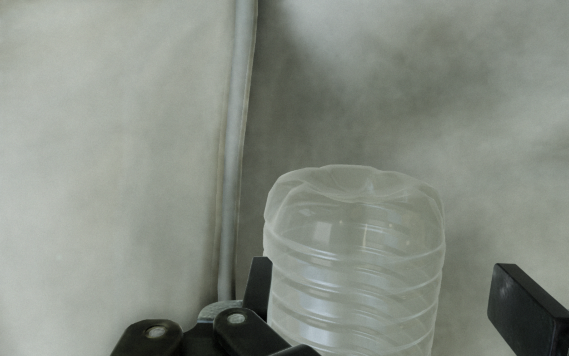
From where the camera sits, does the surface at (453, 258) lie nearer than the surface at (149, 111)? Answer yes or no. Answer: No
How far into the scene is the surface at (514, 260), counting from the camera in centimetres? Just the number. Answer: 21.4
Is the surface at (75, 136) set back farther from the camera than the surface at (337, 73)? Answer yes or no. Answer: No
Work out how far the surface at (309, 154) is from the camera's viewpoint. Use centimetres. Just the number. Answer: 19.1
